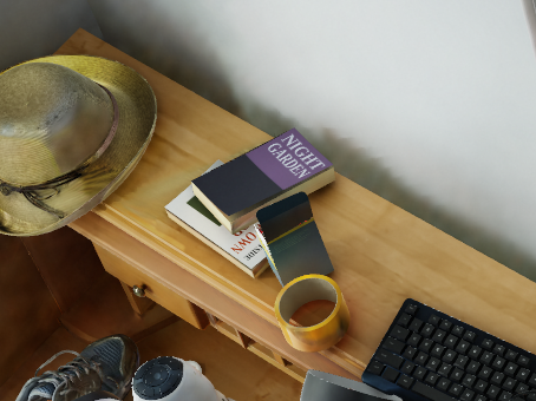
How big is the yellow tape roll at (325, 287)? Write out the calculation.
True size ≈ 10.4 cm
Opposite edges: (297, 277), (326, 348)
Size in pixels = √((326 - 297)² + (348 - 277)²) = 77 px
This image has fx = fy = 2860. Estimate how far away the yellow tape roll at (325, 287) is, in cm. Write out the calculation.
Distance = focal length × true size / size in pixels = 2860 × 10.4 / 77 = 386.3 cm
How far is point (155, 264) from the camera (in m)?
3.971
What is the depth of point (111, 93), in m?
4.060
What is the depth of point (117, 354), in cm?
428.4
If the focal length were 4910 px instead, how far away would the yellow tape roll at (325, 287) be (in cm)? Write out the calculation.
Distance = focal length × true size / size in pixels = 4910 × 10.4 / 77 = 663.2 cm
